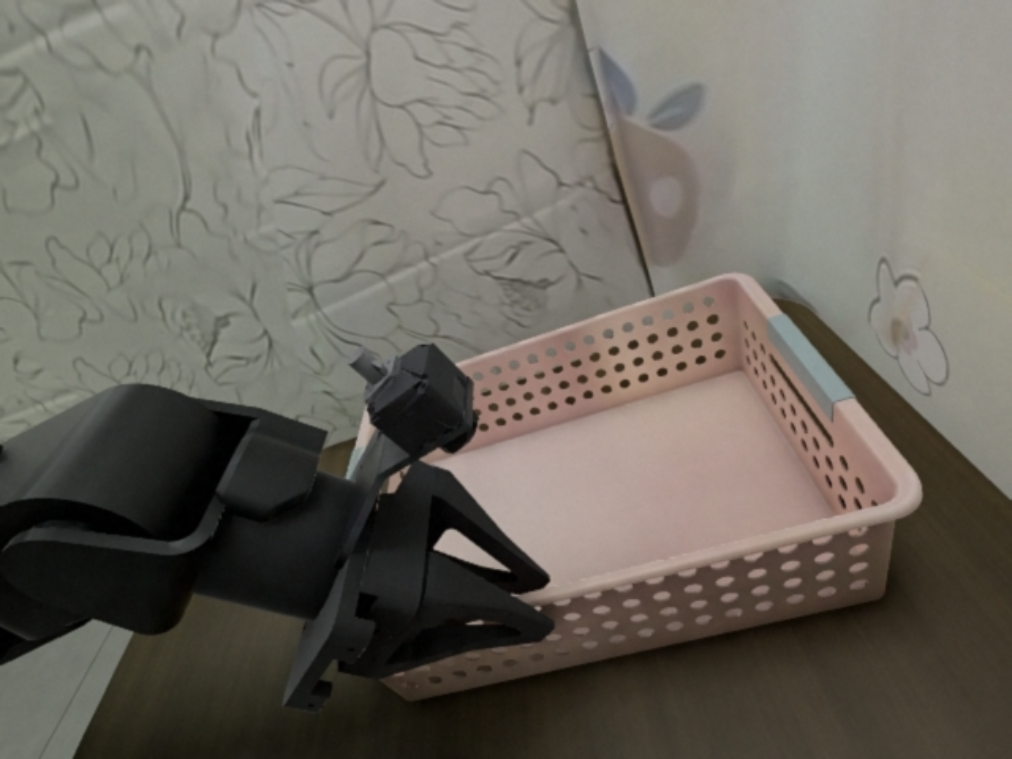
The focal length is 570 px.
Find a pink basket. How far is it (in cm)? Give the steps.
Position in the image: (587, 500)
Opposite edges: (593, 318), (665, 646)
Size in pixels = √((665 - 593)² + (646 - 318)²) = 336 px
Actual size ≈ 21.8 cm
Depth = focal length · actual size / size in pixels = 570 · 21.8 / 336 = 37.0 cm
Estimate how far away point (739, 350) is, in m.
0.421
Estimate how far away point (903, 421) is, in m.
0.353
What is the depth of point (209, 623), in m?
0.435
